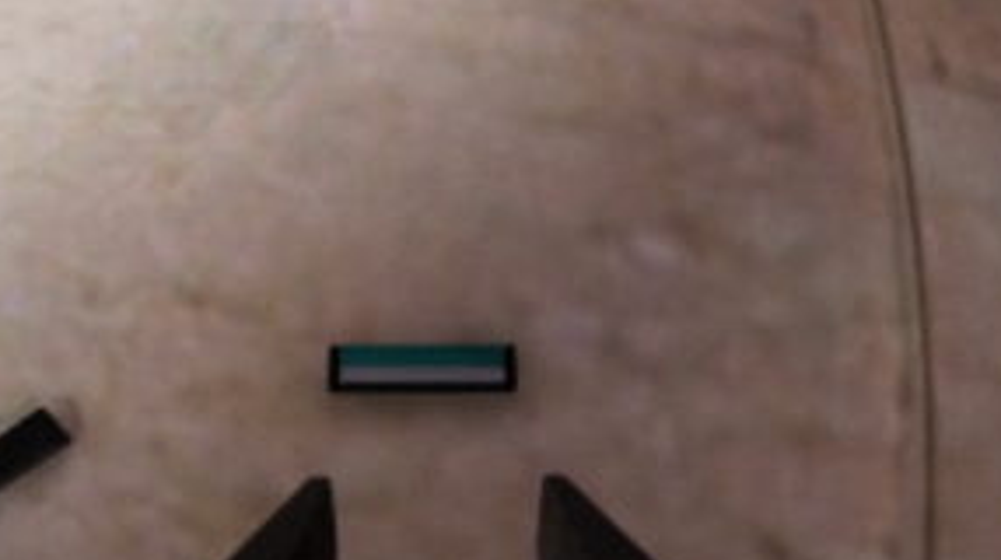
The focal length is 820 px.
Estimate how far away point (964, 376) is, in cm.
17.6
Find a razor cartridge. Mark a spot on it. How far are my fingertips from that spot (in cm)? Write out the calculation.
Where the fingertips would meet: pixel (437, 510), depth ≈ 11.3 cm
Razor cartridge: pixel (425, 365), depth ≈ 17.3 cm
Forward = object depth - fingertip depth = 17.3 - 11.3 = 6.0 cm
Right of the fingertips ≈ -0.2 cm
Down from the fingertips ≈ -1.6 cm
Straight-line distance = √(forward² + right² + down²) = √(6.0² + (-0.2)² + (-1.6)²) = 6.2 cm
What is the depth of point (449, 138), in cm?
20.0
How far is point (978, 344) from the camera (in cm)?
17.9
